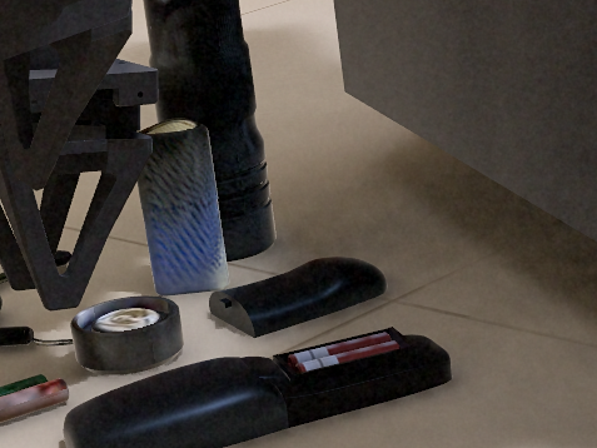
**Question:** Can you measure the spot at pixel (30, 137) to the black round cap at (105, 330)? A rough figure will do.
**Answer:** ~19 cm

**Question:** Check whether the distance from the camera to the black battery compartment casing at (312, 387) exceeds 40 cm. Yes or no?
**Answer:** yes

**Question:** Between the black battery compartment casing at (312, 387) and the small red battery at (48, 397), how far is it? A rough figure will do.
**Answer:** ~12 cm

